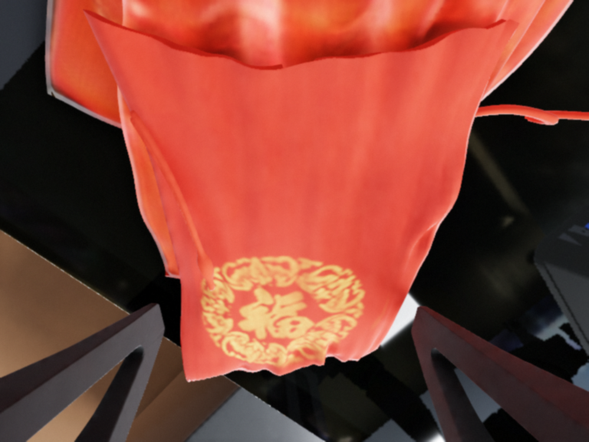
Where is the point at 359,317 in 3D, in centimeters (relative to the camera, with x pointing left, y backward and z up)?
(-2.5, -10.6, -3.7)

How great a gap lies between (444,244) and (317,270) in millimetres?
74

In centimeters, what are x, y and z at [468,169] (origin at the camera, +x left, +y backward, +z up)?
(-7.7, -12.1, 2.2)

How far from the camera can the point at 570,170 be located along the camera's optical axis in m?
0.126

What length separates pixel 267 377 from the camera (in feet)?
0.447

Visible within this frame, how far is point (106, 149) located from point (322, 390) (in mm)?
148

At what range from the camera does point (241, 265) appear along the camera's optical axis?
0.093 metres

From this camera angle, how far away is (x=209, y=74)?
0.184ft

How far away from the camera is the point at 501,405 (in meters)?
0.065

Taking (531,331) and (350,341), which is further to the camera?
(531,331)

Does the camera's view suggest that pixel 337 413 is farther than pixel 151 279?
Yes

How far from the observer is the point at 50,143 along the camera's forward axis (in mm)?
100

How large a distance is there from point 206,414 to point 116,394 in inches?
14.71

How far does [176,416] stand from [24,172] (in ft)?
1.648

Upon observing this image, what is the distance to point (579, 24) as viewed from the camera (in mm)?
110

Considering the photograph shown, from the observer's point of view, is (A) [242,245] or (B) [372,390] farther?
(B) [372,390]

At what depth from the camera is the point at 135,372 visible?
0.295 feet
